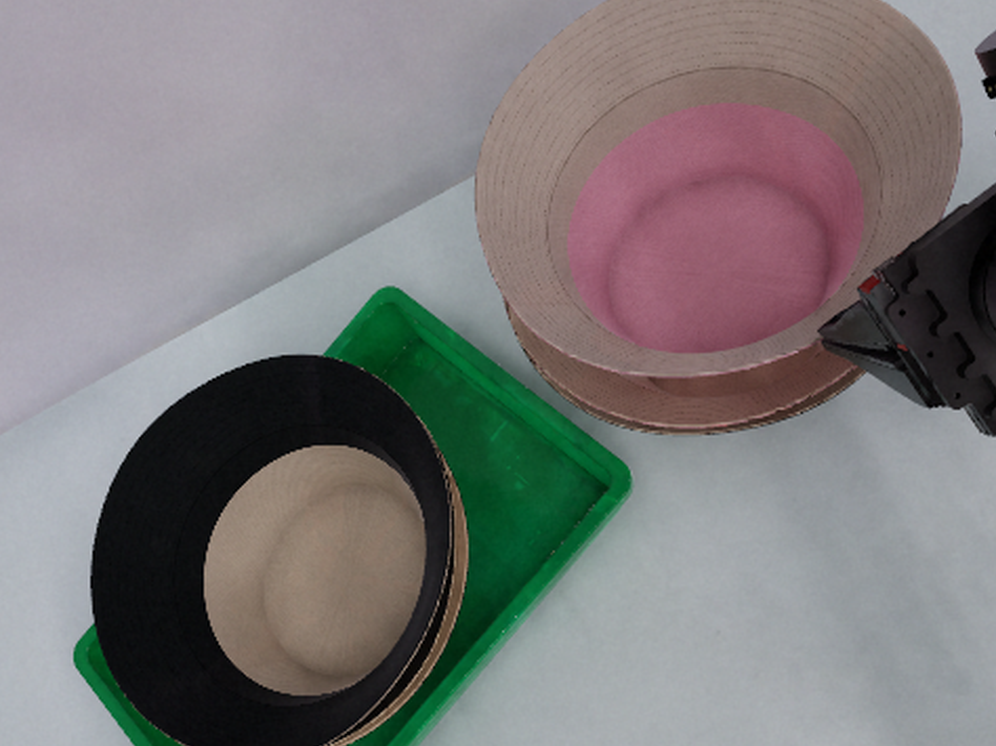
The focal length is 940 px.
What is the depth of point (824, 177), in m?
0.56
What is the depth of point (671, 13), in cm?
54.1
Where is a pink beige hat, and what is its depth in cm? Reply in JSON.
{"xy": [732, 156], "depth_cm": 60.2}
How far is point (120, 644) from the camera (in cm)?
59.1
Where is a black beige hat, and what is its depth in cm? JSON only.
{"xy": [261, 576], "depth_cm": 69.4}
